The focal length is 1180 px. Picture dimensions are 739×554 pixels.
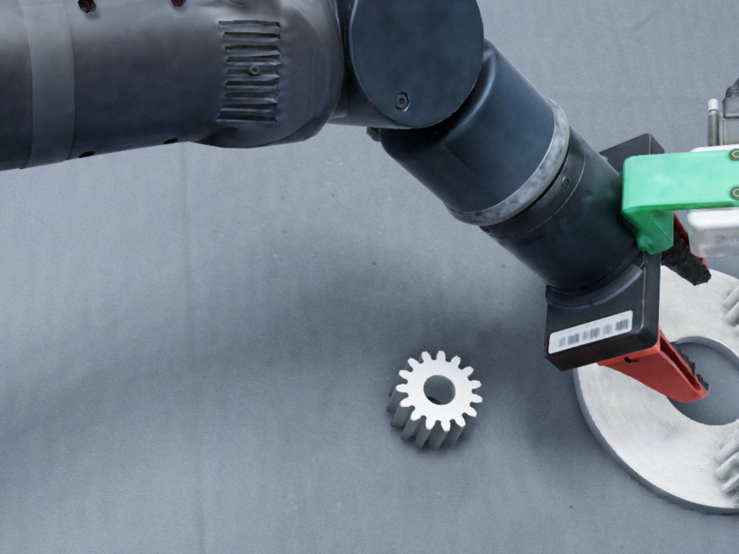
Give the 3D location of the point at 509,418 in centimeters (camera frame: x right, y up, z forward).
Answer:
(6.9, -7.1, 58.9)

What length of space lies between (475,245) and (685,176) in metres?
0.17

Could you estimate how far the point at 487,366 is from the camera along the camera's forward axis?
0.60 metres

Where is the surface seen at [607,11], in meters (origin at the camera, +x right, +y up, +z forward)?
(0.149, 0.166, 0.742)

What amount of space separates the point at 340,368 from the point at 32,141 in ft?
0.82

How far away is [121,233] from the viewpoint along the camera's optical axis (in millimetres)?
605

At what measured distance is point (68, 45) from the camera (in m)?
0.36

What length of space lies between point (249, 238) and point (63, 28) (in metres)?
0.26

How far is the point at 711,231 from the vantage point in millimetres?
476

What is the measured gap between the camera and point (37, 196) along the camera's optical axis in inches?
23.90

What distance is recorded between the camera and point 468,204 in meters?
0.47

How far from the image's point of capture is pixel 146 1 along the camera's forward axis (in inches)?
14.97

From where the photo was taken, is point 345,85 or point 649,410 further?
point 649,410

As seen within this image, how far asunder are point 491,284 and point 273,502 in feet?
0.55

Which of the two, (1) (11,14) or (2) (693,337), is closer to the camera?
(1) (11,14)

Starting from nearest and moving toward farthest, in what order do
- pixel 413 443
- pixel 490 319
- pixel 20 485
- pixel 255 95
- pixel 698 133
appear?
1. pixel 255 95
2. pixel 20 485
3. pixel 413 443
4. pixel 490 319
5. pixel 698 133

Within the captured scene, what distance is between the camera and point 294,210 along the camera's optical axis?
629 mm

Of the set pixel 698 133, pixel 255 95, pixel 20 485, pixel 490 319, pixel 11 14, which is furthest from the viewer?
pixel 698 133

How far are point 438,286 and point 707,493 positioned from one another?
0.17 m

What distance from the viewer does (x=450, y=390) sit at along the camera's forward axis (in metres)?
0.57

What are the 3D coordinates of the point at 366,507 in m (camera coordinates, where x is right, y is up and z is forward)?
(-0.001, -0.108, 0.554)

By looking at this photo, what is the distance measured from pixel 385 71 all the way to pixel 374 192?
23.2cm

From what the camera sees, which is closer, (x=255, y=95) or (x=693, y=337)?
(x=255, y=95)
